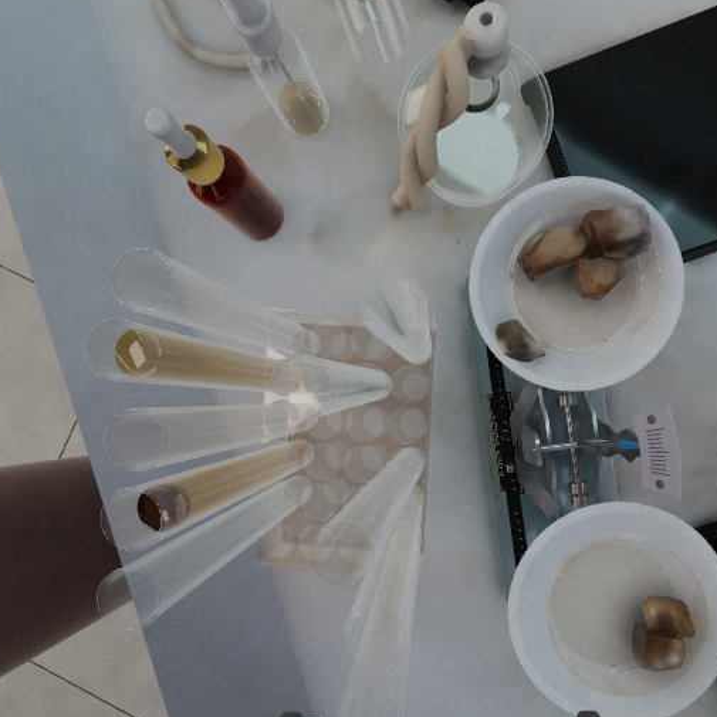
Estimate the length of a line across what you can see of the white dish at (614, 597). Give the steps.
Physical size ≈ 6.0 cm
Opposite edges: (565, 554), (684, 674)
Size in the image = √((684 − 565)² + (674 − 554)²) = 169 px
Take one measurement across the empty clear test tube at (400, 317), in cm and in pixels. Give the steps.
Physical size ≈ 1.7 cm
Opposite edges: (363, 322), (428, 315)
Size in the image = √((428 − 363)² + (322 − 315)²) = 65 px
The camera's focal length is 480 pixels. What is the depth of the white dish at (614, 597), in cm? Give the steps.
Distance from the camera = focal length × physical size ÷ size in the image = 480 × 6.0 ÷ 169 = 17.0 cm
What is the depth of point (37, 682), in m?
1.117
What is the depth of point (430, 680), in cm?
28.8
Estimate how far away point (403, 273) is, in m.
0.285
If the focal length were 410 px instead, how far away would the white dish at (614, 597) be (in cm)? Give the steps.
Distance from the camera = focal length × physical size ÷ size in the image = 410 × 6.0 ÷ 169 = 14.6 cm
